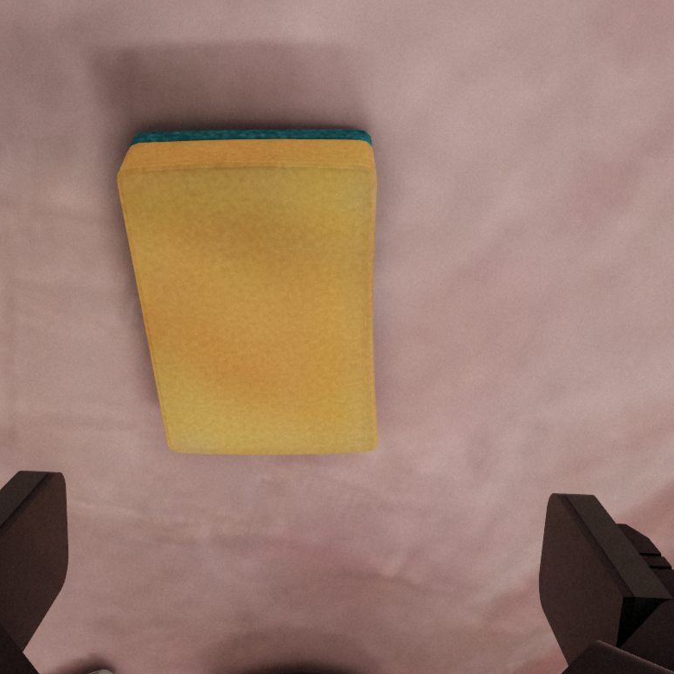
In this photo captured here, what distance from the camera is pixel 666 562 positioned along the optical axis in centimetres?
12.6

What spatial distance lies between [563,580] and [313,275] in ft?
0.398

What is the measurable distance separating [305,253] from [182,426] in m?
0.078

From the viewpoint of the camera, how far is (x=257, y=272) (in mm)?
230

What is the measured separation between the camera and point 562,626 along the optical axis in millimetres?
132

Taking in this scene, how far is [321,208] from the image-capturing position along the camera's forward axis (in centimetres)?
21.8

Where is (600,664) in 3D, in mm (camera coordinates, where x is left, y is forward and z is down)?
(-27, 82, 33)

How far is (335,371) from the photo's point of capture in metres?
0.253

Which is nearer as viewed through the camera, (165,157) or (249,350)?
(165,157)

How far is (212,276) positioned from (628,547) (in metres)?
0.143

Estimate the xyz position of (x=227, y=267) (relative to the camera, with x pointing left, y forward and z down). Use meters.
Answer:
(0.031, 0.229, -0.019)

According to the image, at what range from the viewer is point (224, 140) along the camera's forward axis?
0.224m

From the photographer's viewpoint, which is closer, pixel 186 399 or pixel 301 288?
pixel 301 288

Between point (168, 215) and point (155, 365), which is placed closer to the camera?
point (168, 215)

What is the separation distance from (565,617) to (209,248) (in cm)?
13.7

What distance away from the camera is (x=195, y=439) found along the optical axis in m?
0.270

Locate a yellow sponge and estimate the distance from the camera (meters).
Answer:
(280, 359), 0.249 meters

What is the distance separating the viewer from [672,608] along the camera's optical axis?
0.338ft
